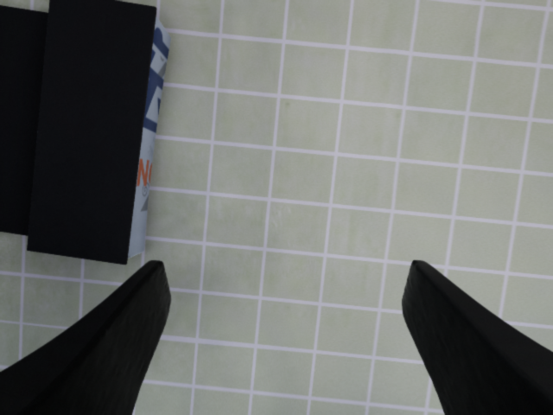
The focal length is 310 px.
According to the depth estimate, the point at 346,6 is 9.1 inches from the camera.
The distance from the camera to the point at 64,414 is 2.5 inches.
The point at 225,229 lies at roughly 9.6 inches from the camera.
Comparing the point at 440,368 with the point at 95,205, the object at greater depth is the point at 95,205.
